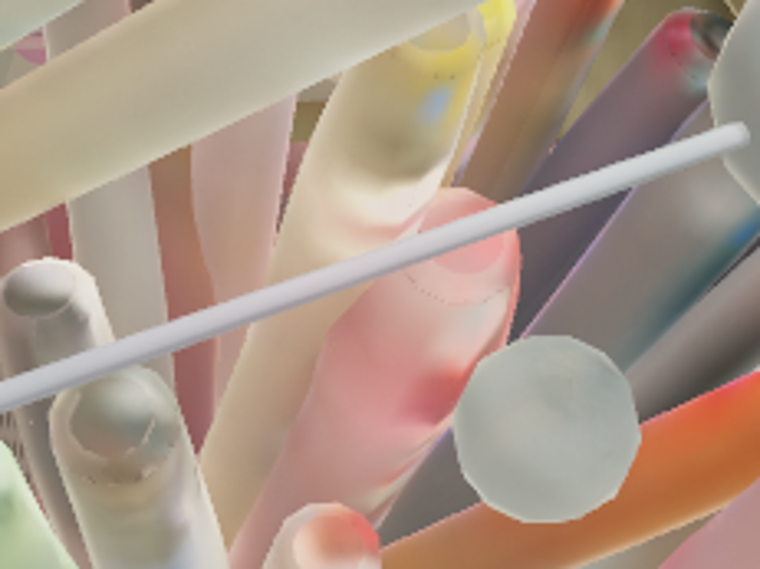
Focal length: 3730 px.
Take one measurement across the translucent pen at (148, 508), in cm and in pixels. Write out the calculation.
True size: about 1.1 cm
Edges: (82, 531), (207, 489)
Size in pixels = sqrt((207 - 82)^2 + (531 - 489)^2) = 132 px
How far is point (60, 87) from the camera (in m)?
0.244
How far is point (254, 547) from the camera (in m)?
0.386
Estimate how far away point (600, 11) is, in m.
0.373
